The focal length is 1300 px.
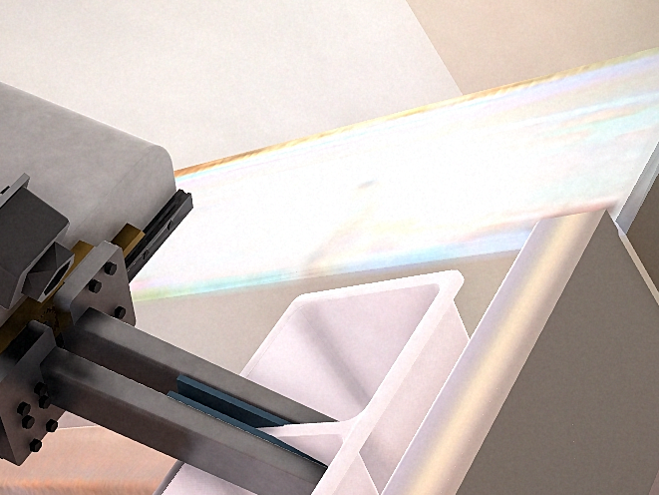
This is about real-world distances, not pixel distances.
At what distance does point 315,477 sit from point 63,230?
0.317ft

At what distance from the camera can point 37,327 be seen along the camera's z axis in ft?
1.22

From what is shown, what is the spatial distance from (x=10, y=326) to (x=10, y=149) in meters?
0.07

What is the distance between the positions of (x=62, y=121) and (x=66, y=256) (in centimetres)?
8.2

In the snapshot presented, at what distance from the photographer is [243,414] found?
14.31 inches

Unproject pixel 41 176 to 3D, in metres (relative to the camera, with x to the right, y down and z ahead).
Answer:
(-0.090, -0.022, 0.408)

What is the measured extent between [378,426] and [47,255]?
0.10m

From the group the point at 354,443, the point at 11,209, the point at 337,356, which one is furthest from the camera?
the point at 337,356

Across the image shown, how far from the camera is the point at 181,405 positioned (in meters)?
0.36

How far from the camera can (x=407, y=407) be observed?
35.2 centimetres

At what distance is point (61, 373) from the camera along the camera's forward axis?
371 mm

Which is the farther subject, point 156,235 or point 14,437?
point 156,235

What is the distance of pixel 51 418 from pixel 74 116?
10.2 centimetres

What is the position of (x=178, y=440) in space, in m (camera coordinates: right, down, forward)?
(-0.042, 0.054, 0.364)

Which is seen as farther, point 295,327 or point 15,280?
point 295,327

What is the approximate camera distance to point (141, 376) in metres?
0.38

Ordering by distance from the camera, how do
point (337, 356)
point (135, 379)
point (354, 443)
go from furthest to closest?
point (337, 356)
point (135, 379)
point (354, 443)

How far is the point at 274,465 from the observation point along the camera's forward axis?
0.35m

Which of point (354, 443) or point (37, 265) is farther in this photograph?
point (37, 265)

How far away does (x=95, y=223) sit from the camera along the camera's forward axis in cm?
40.2

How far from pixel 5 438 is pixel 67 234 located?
6.3 cm

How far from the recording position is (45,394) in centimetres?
38.3

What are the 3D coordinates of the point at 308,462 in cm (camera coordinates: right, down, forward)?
(-0.6, 5.8, 34.9)
